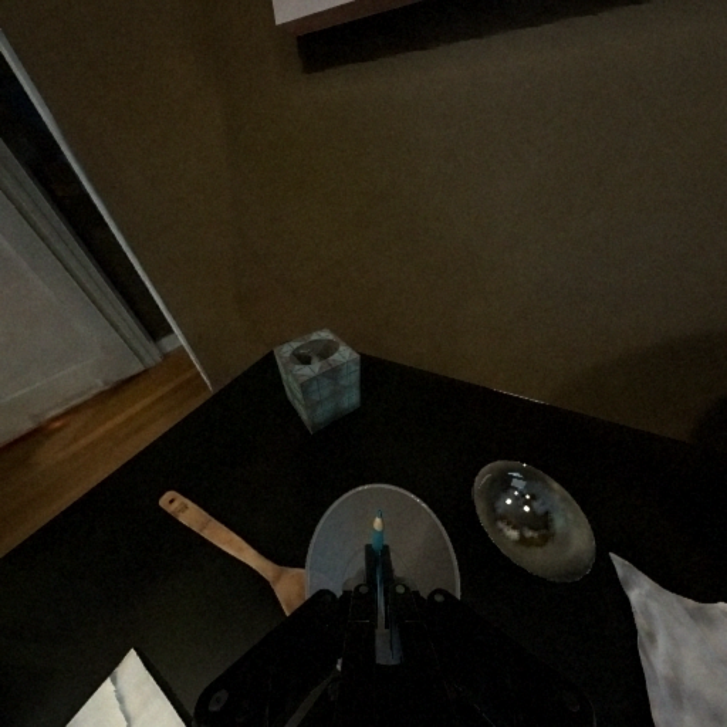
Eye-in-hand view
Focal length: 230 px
ok so the spot at pixel (x=604, y=594) and the spot at pixel (x=68, y=438), which one is further away from the camera in this shot
The spot at pixel (x=68, y=438).
What distance separates the spot at pixel (x=68, y=438) from the metal bowl @ (x=550, y=548)? A rough figure will do.
209 centimetres.
What is the depth value of the wooden spoon @ (x=223, y=537)? A rough figure will do.
30 centimetres.
What's the camera depth reading for the metal bowl @ (x=550, y=548)? A rough figure will do.
28 centimetres.
How far away does the spot at pixel (x=712, y=290) sit from the point where this was shot? A rough figure will do.
30 centimetres.
